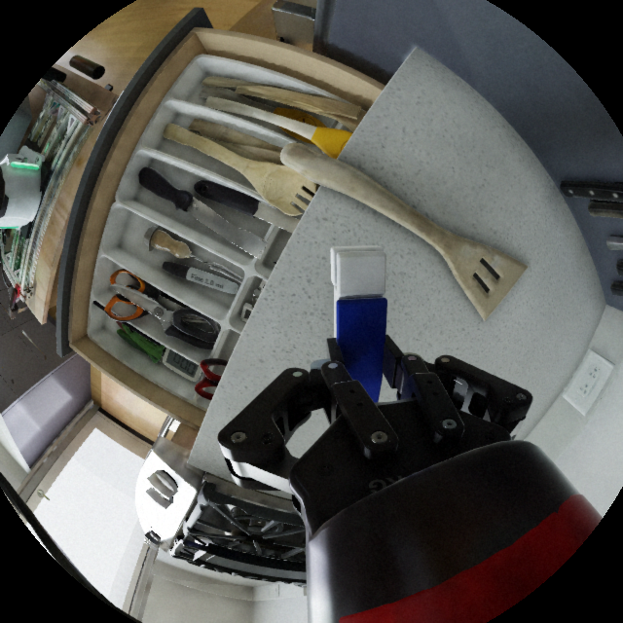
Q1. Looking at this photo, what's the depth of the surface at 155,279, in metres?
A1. approximately 0.344 meters

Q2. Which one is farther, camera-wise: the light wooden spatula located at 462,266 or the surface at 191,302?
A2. the surface at 191,302

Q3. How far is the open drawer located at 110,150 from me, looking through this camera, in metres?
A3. approximately 0.223 meters

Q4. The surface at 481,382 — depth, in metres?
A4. approximately 0.095 meters

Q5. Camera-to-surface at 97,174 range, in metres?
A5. approximately 0.231 meters

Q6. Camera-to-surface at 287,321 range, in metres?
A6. approximately 0.244 meters

